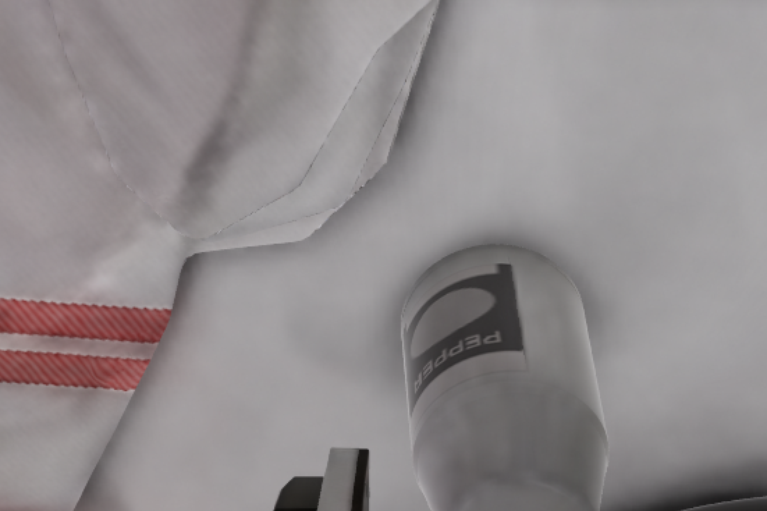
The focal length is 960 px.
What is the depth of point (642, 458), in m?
0.26
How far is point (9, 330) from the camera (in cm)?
22.9
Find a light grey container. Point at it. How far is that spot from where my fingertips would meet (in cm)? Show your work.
Where the fingertips would meet: pixel (565, 490), depth ≈ 16.7 cm
Light grey container: pixel (542, 465), depth ≈ 17.0 cm
Forward = object depth - fingertip depth = 17.0 - 16.7 = 0.3 cm
Right of the fingertips ≈ -0.3 cm
Down from the fingertips ≈ -0.4 cm
Total distance = √(forward² + right² + down²) = √(0.3² + (-0.3)² + (-0.4)²) = 0.6 cm
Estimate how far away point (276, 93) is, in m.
0.20
